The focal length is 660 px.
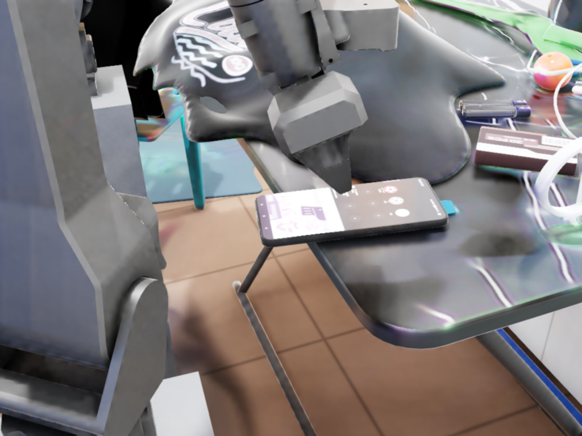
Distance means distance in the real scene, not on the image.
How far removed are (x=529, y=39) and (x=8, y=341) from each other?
83.8 cm

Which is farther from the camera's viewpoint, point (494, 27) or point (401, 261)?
point (494, 27)

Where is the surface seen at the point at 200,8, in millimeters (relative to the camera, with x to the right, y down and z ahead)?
(-133, -309, 975)

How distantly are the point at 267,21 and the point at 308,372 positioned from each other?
3.111 feet

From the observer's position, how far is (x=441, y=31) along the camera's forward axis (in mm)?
1005

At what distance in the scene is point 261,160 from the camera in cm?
68.1

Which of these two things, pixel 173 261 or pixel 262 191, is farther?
pixel 262 191

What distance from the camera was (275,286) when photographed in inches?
59.63

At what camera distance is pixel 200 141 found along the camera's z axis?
2.397 ft

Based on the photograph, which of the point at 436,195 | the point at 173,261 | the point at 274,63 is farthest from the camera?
the point at 173,261

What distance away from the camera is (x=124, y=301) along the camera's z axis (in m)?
0.29

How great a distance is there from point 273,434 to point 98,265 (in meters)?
0.97

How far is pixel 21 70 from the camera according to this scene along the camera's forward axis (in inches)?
9.26

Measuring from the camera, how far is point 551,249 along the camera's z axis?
1.787ft

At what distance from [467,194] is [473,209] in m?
0.03

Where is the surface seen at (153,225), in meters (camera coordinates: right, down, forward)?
(-0.066, 0.004, 0.317)

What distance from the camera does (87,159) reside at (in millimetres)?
278
